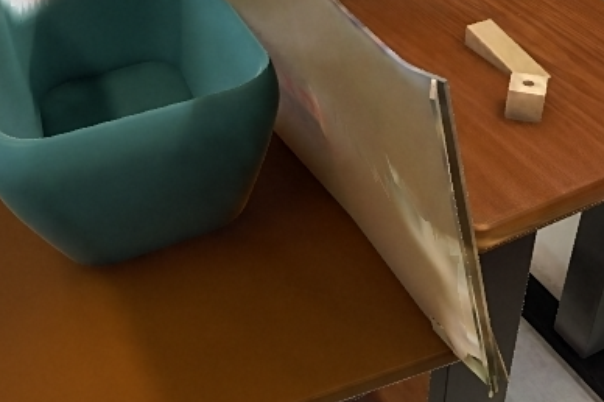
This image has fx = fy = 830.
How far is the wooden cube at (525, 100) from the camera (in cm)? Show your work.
Physical span ≈ 3.9 cm
Edges: (522, 121), (529, 75)
Apparent span = √((529 − 522)² + (121 − 75)²) = 47 px
Distance = focal length × physical span ÷ apparent span = 830 × 3.9 ÷ 47 = 68.9 cm
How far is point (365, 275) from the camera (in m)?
0.732
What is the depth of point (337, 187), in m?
0.774
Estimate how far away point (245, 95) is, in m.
0.649
